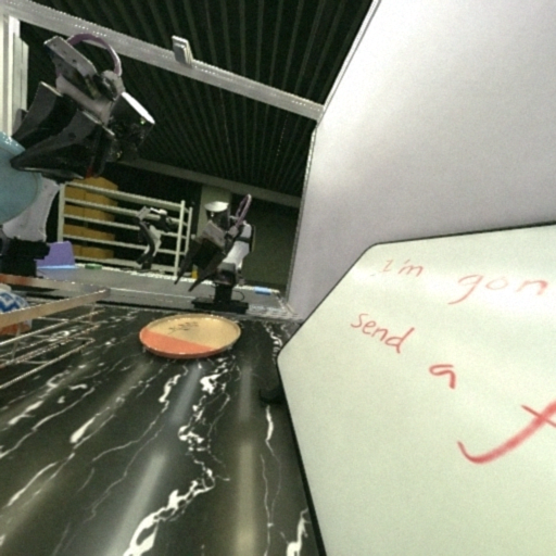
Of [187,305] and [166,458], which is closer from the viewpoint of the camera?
[166,458]

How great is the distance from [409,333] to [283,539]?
191 mm

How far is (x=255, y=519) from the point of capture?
0.435 ft

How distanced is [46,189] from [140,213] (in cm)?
63.8

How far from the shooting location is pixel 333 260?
496mm

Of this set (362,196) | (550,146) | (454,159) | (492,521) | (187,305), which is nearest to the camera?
(492,521)

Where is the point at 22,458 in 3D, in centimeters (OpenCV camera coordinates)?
(-22.3, 15.8, 14.5)

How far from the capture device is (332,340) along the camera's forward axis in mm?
236

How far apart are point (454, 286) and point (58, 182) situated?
88.6 cm

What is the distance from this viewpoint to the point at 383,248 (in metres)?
0.292

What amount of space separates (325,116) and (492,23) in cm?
71.8

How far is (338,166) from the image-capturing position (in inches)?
21.79

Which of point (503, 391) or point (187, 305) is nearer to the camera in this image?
point (503, 391)

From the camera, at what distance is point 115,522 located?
120 mm

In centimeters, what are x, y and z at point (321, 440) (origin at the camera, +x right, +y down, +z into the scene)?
(4.1, 15.3, 15.7)

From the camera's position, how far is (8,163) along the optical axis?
0.718 ft

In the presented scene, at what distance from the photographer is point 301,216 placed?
0.905 m

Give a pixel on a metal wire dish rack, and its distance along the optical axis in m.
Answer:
(61, 305), 0.208 m
